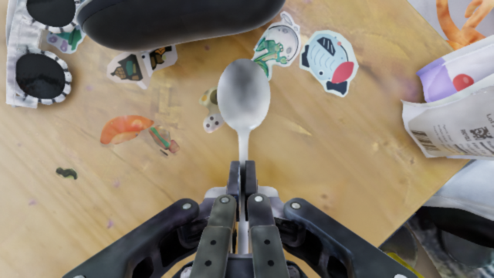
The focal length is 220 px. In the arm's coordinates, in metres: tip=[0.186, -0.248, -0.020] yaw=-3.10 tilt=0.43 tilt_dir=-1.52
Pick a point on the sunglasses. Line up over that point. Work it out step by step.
Sunglasses: at (45, 74)
Going straight down, the gripper lands at: (244, 163)
Error right in the image ≈ -0.175 m
Error up in the image ≈ 0.080 m
Image right, in the arm's axes = (cos(yaw), sin(yaw)) = (cos(-3.10), sin(-3.10)) = (-0.999, -0.042)
Image up, in the arm's axes = (-sin(yaw), cos(yaw)) = (0.042, -0.999)
Move = error right × image right + error up × image up = -0.175 × (-0.999, -0.042) + 0.080 × (0.042, -0.999) = (0.178, -0.073) m
Target = tip + move = (0.186, -0.248) + (0.178, -0.073) = (0.364, -0.321) m
Length of the move = √(0.178² + (-0.073)²) = 0.192 m
Lined up before the move (within 0.02 m)? 0.192 ≥ 0.02, so no
